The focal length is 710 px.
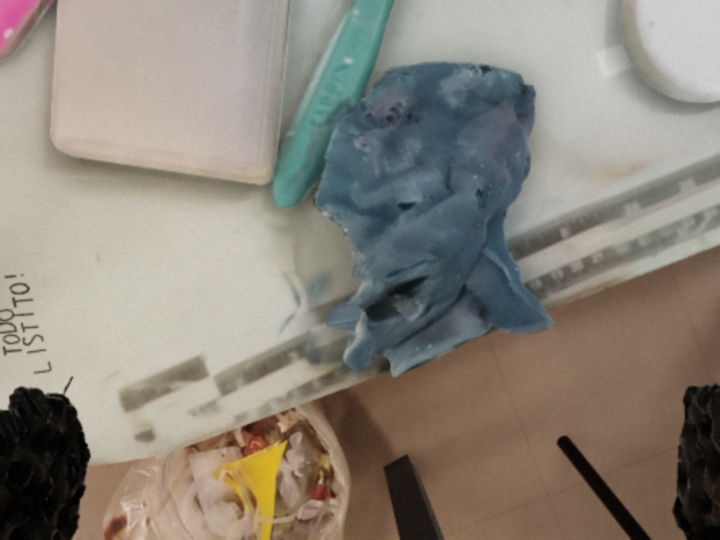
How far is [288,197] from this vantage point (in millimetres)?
291

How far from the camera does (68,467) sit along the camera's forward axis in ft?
0.312

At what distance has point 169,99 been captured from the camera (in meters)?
0.278

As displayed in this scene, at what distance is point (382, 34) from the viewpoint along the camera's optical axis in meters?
0.291

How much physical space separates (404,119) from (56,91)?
138 millimetres

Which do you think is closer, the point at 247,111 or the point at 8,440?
the point at 8,440

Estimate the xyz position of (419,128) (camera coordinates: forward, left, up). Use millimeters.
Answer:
(275, -23, 55)

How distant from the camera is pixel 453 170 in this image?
26.7 centimetres

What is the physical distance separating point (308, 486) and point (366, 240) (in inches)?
26.52

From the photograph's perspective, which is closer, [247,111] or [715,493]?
[715,493]

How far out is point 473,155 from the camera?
0.856 ft

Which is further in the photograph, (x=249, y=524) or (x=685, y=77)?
(x=249, y=524)

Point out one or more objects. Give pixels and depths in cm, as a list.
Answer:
- blue rag (414,251): 25.5 cm

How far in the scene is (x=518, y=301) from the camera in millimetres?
284

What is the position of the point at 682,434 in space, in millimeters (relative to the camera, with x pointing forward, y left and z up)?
(98, -44, -22)

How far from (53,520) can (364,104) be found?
219 mm

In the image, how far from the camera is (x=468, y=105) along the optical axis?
0.920ft

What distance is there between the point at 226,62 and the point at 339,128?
5.2 centimetres
